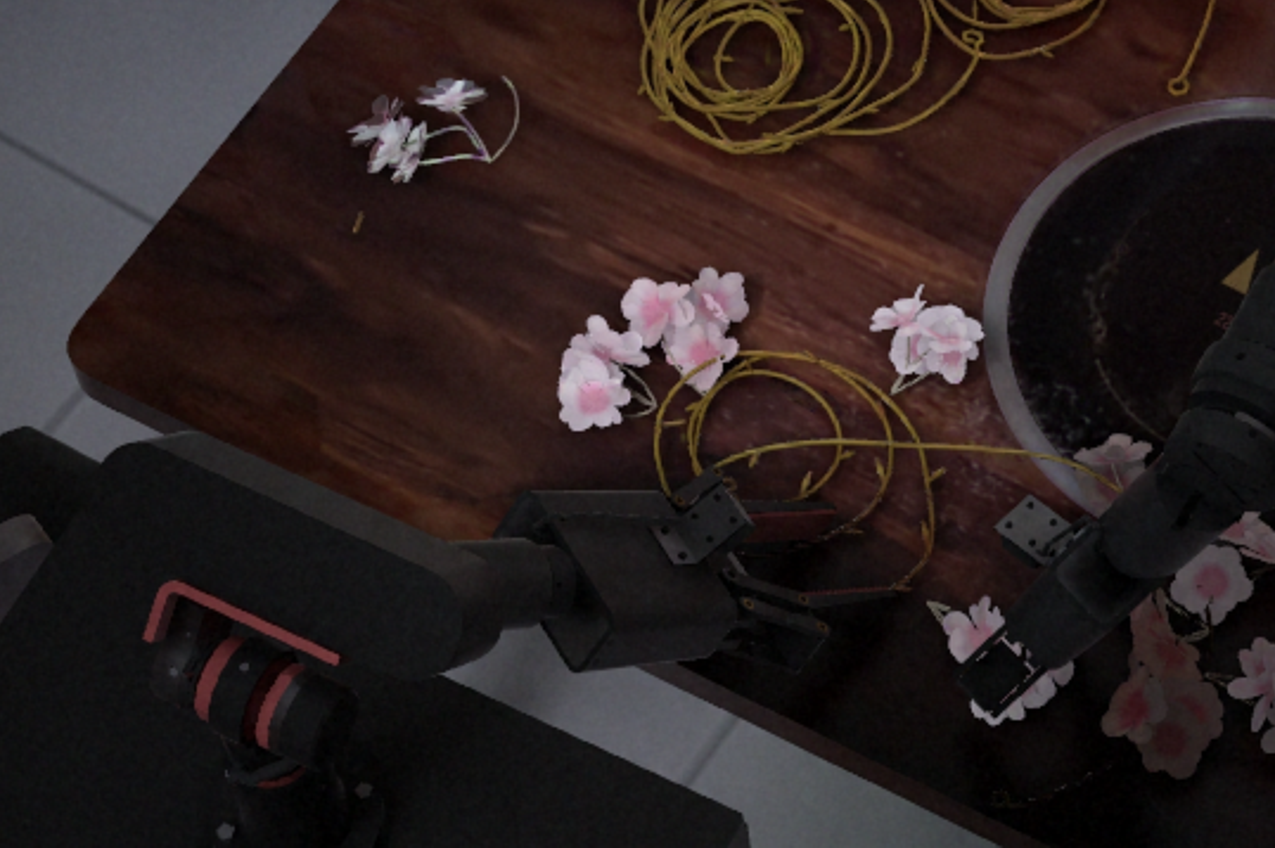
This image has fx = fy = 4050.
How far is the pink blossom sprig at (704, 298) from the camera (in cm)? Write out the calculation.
True span ≈ 5.9 cm
Endpoints: (661, 348), (728, 272)
Span in pixels = √((728 − 661)² + (348 − 272)²) = 101 px
Depth = focal length × true span / span in pixels = 4050 × 5.9 / 101 = 236.6 cm
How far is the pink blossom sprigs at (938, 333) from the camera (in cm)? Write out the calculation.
True span ≈ 5.1 cm
Endpoints: (893, 347), (978, 322)
Span in pixels = √((978 − 893)² + (347 − 322)²) = 89 px
Depth = focal length × true span / span in pixels = 4050 × 5.1 / 89 = 232.1 cm
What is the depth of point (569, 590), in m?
2.063
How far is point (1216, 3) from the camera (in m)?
2.434
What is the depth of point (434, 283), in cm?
236.4
